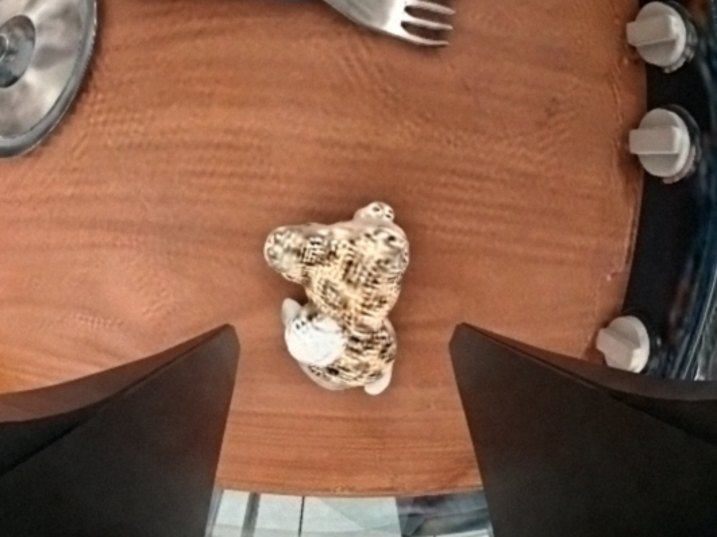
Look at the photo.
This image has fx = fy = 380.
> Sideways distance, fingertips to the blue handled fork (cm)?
Around 0.9 centimetres right.
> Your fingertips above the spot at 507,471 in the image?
Yes.
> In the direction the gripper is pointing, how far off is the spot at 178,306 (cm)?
3.2 centimetres ahead.
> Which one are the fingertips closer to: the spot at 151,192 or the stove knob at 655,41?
closer: the spot at 151,192
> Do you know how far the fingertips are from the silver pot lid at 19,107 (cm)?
The fingertips are 16.7 centimetres from the silver pot lid.
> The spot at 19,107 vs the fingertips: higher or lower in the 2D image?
In the 2D image, the spot at 19,107 appears higher than the fingertips.
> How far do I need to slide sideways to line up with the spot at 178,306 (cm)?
6.7 centimetres left, approximately.
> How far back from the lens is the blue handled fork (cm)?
Its depth is about 11.2 centimetres.
